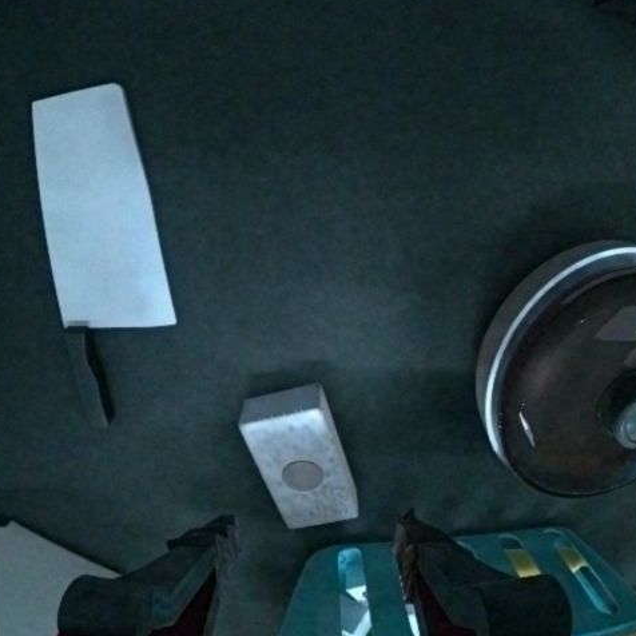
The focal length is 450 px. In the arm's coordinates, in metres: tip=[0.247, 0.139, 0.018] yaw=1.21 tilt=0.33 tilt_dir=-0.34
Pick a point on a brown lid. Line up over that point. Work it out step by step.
Brown lid: at (577, 434)
Going straight down, the gripper lands at: (317, 446)
Offset right in the picture ~ 0.108 m
Offset up in the picture ~ 0.017 m
Picture right, in the arm's axes = (cos(yaw), sin(yaw)) = (cos(1.21), sin(1.21)) = (0.353, 0.936)
Picture up, in the arm's axes = (-sin(yaw), cos(yaw)) = (-0.936, 0.353)
Move = offset right * picture right + offset up * picture up = 0.108 * (0.353, 0.936) + 0.017 * (-0.936, 0.353) = (0.022, 0.107) m
Target = tip + move = (0.247, 0.139) + (0.022, 0.107) = (0.269, 0.246) m
Distance to move = sqrt(0.022**2 + 0.107**2) = 0.109 m
Already lined up (within 0.02 m)? 0.109 >= 0.02, so no
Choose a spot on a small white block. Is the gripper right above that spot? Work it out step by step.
Small white block: at (269, 422)
Going straight down, the gripper lands at: (317, 446)
Offset right in the picture ~ -0.020 m
Offset up in the picture ~ 0.014 m
Picture right, in the arm's axes = (cos(yaw), sin(yaw)) = (cos(1.21), sin(1.21)) = (0.353, 0.936)
Picture up, in the arm's axes = (-sin(yaw), cos(yaw)) = (-0.936, 0.353)
Move = offset right * picture right + offset up * picture up = -0.020 * (0.353, 0.936) + 0.014 * (-0.936, 0.353) = (-0.020, -0.014) m
Target = tip + move = (0.247, 0.139) + (-0.020, -0.014) = (0.227, 0.125) m
Distance to move = sqrt((-0.020)**2 + (-0.014)**2) = 0.024 m
Lined up (within 0.02 m)? 0.024 >= 0.02, so no
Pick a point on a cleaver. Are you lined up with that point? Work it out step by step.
Cleaver: at (106, 182)
Going straight down, the gripper lands at: (317, 446)
Offset right in the picture ~ -0.085 m
Offset up in the picture ~ 0.112 m
Picture right, in the arm's axes = (cos(yaw), sin(yaw)) = (cos(1.21), sin(1.21)) = (0.353, 0.936)
Picture up, in the arm's axes = (-sin(yaw), cos(yaw)) = (-0.936, 0.353)
Move = offset right * picture right + offset up * picture up = -0.085 * (0.353, 0.936) + 0.112 * (-0.936, 0.353) = (-0.135, -0.040) m
Target = tip + move = (0.247, 0.139) + (-0.135, -0.040) = (0.112, 0.099) m
Distance to move = sqrt((-0.135)**2 + (-0.040)**2) = 0.141 m
Lined up (within 0.02 m)? 0.141 >= 0.02, so no
